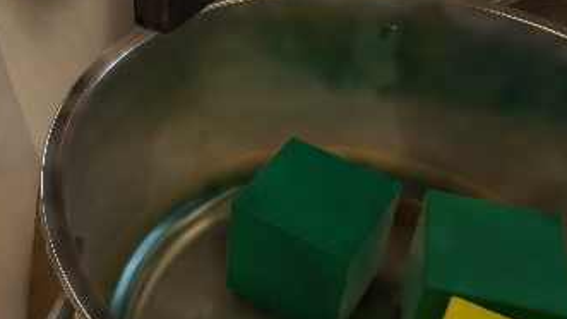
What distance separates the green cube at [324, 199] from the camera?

Approx. 18.0 cm

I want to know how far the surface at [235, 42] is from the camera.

Approx. 19.1 cm

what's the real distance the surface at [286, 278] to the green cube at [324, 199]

Approx. 2.0 cm

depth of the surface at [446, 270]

Approx. 16.8 cm

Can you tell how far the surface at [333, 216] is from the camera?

Approx. 17.6 cm

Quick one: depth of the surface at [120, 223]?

Approx. 18.9 cm

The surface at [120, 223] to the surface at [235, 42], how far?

Approx. 5.3 cm

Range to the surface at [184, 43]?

Approx. 18.0 cm

